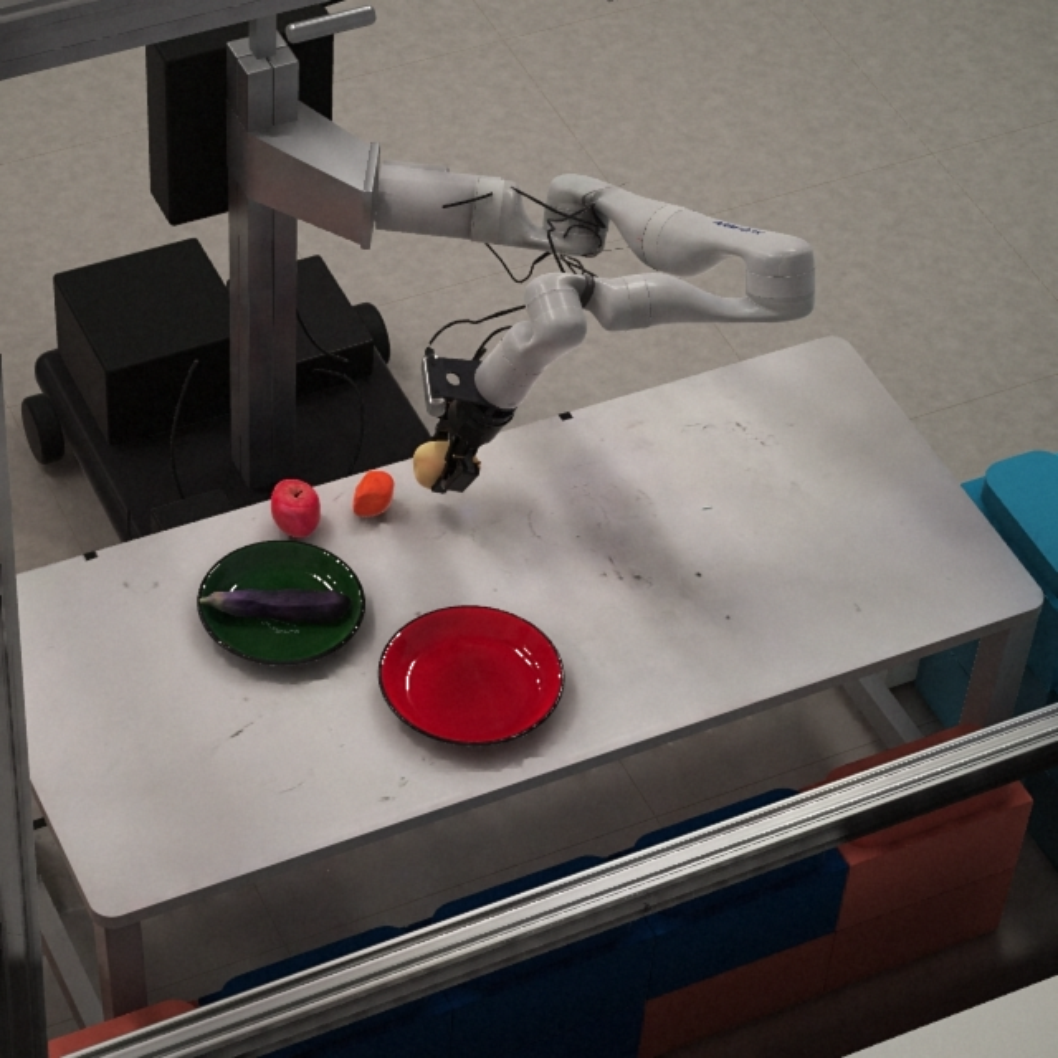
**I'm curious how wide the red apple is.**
0.2 feet

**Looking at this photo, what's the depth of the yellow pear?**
14.4 feet

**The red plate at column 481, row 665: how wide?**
0.8 feet

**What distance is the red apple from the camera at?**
14.4 feet

